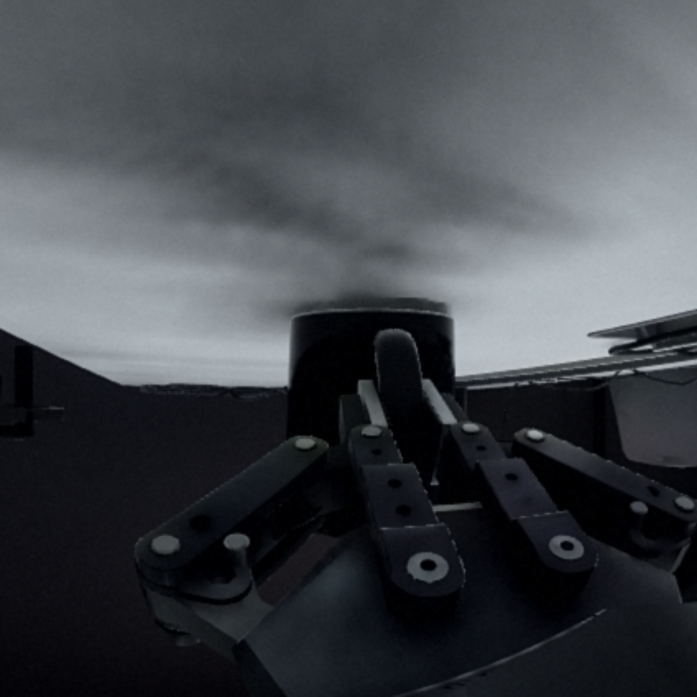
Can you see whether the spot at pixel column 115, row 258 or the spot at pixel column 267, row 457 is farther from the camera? The spot at pixel column 115, row 258.
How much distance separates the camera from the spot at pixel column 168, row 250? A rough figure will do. 12 cm.
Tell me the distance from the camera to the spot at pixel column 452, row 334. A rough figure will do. 21 cm.
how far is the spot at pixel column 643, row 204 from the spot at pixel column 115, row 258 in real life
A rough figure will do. 15 cm.
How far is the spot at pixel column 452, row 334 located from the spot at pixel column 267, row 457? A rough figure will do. 13 cm.
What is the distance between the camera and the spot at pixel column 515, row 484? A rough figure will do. 9 cm.
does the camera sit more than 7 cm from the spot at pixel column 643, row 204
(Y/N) Y.
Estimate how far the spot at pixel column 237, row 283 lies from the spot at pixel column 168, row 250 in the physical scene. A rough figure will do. 4 cm.
